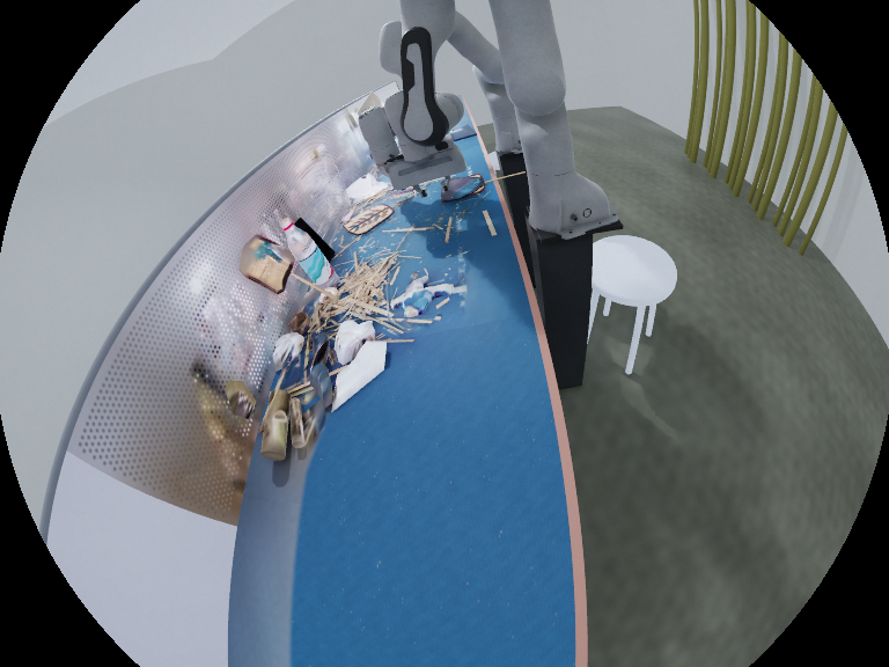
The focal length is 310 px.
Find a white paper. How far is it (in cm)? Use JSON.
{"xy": [346, 382], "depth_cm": 55.0}
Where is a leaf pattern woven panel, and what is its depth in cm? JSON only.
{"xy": [365, 220], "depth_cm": 99.2}
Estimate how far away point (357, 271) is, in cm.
80.4
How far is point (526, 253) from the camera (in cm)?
141.8
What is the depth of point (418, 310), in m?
0.625
